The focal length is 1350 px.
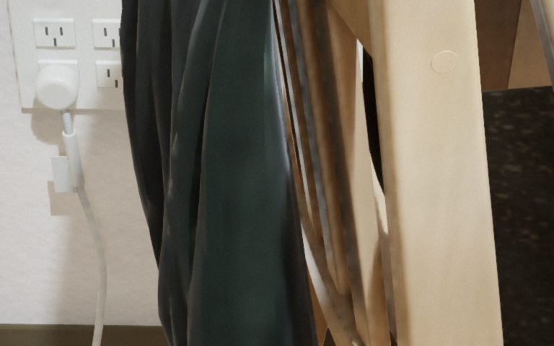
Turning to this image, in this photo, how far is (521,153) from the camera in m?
0.975

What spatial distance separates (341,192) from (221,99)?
0.126 m

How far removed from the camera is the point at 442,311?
0.547m

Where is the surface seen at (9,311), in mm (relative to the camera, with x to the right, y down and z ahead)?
(-266, 138, 1336)

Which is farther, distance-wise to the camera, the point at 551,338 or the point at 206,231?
the point at 551,338

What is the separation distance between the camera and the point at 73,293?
131.9 centimetres

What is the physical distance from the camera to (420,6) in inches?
17.54

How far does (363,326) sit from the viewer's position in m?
0.710

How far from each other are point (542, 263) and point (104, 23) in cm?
42.0

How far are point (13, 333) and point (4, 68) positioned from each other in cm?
32.9

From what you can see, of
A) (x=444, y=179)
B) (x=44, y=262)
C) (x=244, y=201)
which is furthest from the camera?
(x=44, y=262)

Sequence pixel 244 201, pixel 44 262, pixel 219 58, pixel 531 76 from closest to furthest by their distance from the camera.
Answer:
pixel 219 58 → pixel 244 201 → pixel 531 76 → pixel 44 262

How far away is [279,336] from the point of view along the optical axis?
62.9 centimetres

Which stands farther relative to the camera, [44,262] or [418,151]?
[44,262]

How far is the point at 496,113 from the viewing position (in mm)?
1010

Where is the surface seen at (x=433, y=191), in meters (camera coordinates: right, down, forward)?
(0.058, 0.007, 0.502)

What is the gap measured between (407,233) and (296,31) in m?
0.162

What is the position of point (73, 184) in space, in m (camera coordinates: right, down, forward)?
(-0.179, 0.010, 1.186)

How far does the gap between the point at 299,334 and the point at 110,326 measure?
2.381 ft

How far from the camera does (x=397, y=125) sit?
0.478 meters

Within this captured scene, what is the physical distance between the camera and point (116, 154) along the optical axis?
1.202 metres

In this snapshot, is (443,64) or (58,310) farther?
(58,310)

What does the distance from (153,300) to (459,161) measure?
2.830 ft
